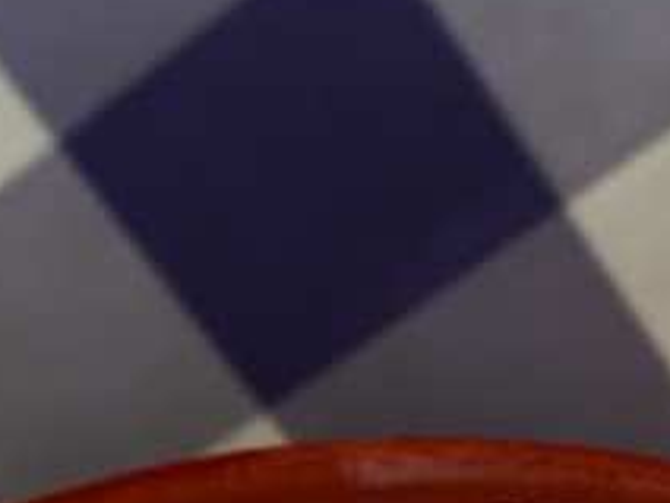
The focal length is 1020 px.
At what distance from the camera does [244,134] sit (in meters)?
0.12

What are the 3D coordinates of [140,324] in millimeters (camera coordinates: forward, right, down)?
(124, -23, 9)

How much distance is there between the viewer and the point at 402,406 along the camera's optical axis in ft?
0.40

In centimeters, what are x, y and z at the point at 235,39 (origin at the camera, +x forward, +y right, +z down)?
(11.8, -1.1, -2.3)

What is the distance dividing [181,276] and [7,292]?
0.068 ft

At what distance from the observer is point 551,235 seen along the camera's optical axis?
0.12 metres

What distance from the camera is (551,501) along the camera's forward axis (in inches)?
2.53

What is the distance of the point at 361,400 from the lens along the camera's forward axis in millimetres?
123

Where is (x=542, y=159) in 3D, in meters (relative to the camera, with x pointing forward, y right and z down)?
(0.117, 0.024, -0.010)

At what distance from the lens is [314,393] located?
0.12m

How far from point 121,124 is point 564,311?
0.06 metres

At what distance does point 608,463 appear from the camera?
6.5 cm

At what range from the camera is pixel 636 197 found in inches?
4.59

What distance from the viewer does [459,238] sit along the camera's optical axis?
119mm
